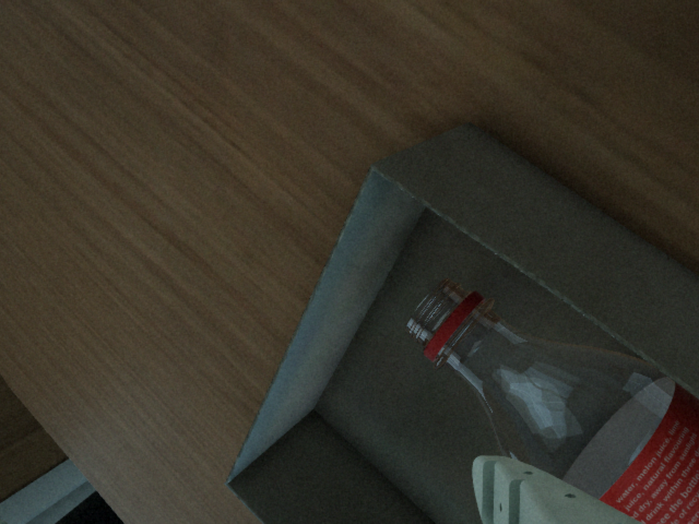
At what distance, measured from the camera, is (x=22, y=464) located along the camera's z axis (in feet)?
5.088

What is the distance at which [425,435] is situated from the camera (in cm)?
29.0

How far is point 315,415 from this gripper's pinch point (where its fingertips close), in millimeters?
220

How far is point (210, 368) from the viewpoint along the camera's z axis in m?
0.381

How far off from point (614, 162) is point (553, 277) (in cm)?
6.5

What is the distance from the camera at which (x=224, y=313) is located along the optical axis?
0.352m

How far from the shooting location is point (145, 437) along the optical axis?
1.533 feet

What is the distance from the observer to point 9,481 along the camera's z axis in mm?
1510

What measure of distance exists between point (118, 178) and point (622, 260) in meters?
0.292

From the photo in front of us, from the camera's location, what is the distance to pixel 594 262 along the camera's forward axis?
0.174 meters

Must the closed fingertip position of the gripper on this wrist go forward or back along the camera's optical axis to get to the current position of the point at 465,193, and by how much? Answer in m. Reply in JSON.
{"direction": "forward", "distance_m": 0.063}

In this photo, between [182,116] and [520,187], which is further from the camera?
[182,116]

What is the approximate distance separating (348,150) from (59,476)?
1.625m

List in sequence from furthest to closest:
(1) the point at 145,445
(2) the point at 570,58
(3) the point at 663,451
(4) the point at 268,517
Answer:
(1) the point at 145,445
(4) the point at 268,517
(2) the point at 570,58
(3) the point at 663,451

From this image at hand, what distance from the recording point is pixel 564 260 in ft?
0.550

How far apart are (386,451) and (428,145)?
178 millimetres

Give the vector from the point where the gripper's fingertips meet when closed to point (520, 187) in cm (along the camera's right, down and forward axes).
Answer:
(4.8, -6.4, 8.1)

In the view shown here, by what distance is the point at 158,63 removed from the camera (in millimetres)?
309

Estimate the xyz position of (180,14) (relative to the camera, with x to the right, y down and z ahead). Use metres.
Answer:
(-0.080, -0.118, 0.288)

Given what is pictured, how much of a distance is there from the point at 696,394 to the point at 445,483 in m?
0.174

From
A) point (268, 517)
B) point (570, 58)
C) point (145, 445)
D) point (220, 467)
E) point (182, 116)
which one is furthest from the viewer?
point (145, 445)

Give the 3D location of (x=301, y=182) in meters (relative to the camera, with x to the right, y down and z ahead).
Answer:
(-0.022, -0.037, 0.281)

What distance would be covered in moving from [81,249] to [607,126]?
0.354 m

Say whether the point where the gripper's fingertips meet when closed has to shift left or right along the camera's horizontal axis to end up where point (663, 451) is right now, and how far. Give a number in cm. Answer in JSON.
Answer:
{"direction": "right", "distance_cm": 8.1}

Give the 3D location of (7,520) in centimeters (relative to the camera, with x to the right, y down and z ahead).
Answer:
(-82.1, 61.9, 145.4)

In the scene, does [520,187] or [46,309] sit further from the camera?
[46,309]
